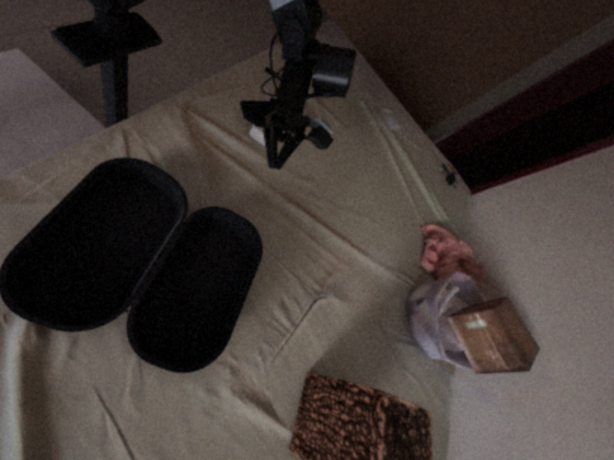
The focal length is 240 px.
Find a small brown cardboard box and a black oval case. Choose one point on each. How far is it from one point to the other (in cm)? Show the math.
Small brown cardboard box: pixel (489, 340), depth ≈ 61.9 cm
Black oval case: pixel (140, 210), depth ≈ 46.9 cm
Difference in the image plane ≈ 87.0 cm
Depth difference = 61.9 - 46.9 = 15.0 cm
Straight-line distance = sqrt(difference in the image plane^2 + depth difference^2) = sqrt(87.0^2 + 15.0^2) = 88.3 cm
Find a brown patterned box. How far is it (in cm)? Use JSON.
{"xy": [349, 427], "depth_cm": 40.0}
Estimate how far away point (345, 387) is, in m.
0.444
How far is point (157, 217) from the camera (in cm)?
48.3
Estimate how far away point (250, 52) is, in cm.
161.2
